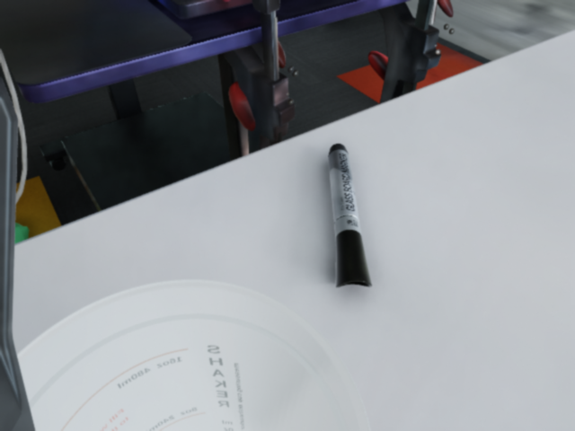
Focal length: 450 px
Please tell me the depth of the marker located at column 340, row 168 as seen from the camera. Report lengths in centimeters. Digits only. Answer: 31.8
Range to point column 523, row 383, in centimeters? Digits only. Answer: 22.3
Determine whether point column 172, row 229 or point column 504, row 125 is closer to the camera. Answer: point column 172, row 229
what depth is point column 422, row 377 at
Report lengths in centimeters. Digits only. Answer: 22.5
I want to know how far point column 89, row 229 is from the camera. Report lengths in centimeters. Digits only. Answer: 30.1
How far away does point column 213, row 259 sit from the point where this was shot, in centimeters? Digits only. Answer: 28.1
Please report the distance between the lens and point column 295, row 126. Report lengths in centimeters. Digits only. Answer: 168.8
